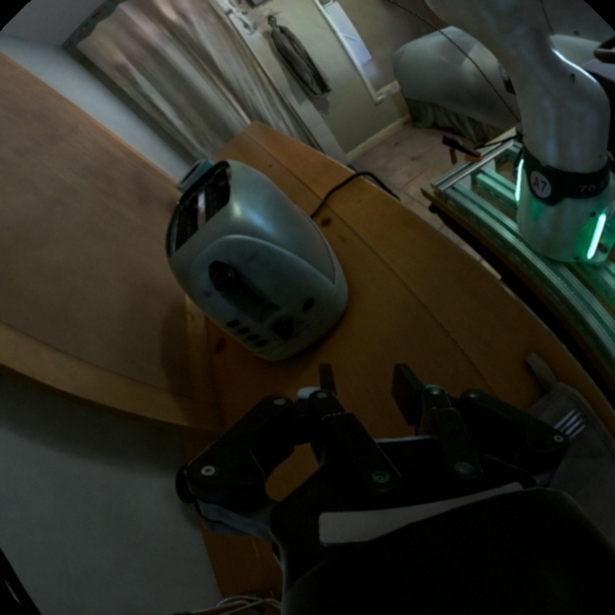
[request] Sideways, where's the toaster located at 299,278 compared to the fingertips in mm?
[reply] Left by 43 millimeters
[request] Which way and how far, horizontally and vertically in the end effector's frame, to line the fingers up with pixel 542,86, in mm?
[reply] Right by 179 millimeters / up by 244 millimeters
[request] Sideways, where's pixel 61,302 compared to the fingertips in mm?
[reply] Left by 338 millimeters
